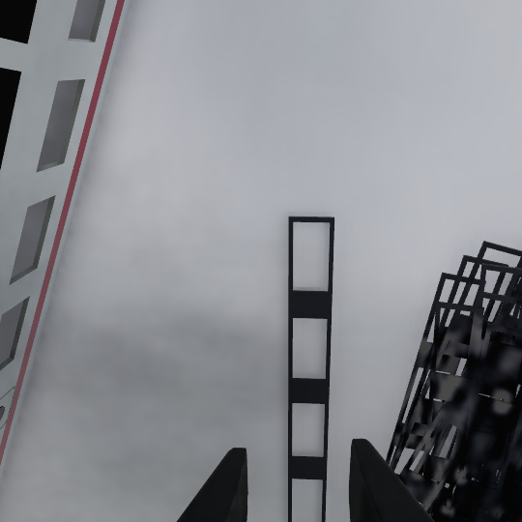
Operator: How should I move — left/right, up/down — so the gripper aims at the black window strip at pixel (310, 388)?
Robot: Right: 0.3 centimeters, up: 0.4 centimeters.
Operator: how far is the surface at (210, 344) away from the gripper tips
Robot: About 3.4 centimeters.
Operator: What's the distance from my viewpoint to the surface at (273, 207)?
Robot: About 11.7 centimeters.
Operator: Compared with the jaws, is the surface at (186, 436) on the left or the right?
Robot: Left.
Operator: teleop check: sideways distance from claw to the surface at (273, 207)?
Robot: Left: 0.5 centimeters.
